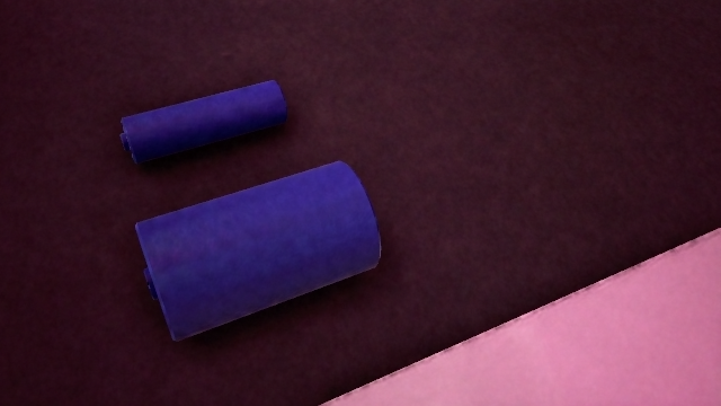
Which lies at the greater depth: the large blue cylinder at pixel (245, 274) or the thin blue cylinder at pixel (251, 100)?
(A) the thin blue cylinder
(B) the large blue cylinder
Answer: (A) the thin blue cylinder
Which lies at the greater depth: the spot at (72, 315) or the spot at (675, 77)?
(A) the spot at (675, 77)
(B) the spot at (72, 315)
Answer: (A) the spot at (675, 77)
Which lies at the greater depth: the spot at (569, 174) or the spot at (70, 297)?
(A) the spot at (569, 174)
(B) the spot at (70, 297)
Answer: (A) the spot at (569, 174)
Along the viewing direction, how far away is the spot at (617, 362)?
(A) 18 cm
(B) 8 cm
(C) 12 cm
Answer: (A) 18 cm
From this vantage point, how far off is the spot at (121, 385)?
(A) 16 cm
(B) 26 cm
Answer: (A) 16 cm
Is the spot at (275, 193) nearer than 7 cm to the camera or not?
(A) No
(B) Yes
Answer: (A) No
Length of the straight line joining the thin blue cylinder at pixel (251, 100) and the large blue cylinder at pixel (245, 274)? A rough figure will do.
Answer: 6 cm
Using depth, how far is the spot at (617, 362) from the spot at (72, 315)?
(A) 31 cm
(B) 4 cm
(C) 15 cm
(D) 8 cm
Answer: (C) 15 cm
